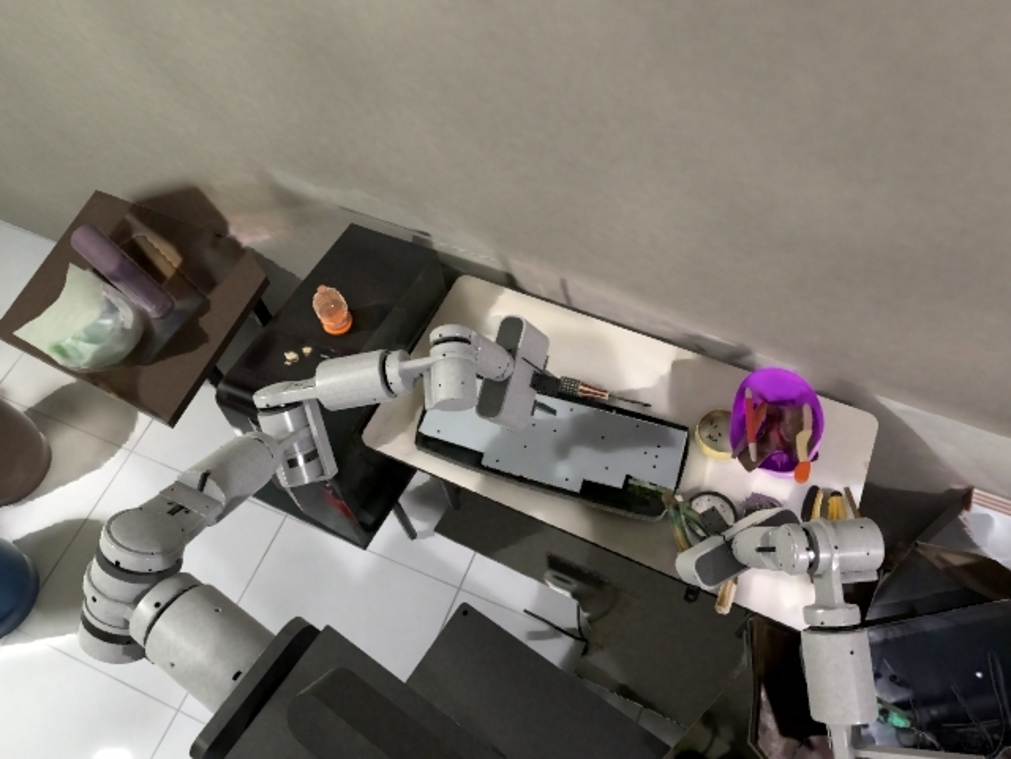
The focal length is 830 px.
Prompt: Edge to edge, how wide is the purple tool cup?
[a] 0.8 ft
[b] 2.0 ft
[c] 0.5 ft
[d] 1.3 ft
Response: c

Prompt: How far does the orange plastic bottle at <330, 310> sit from the green handled pliers at <673, 514>?
[a] 4.3 ft
[b] 1.0 ft
[c] 2.1 ft
Response: c

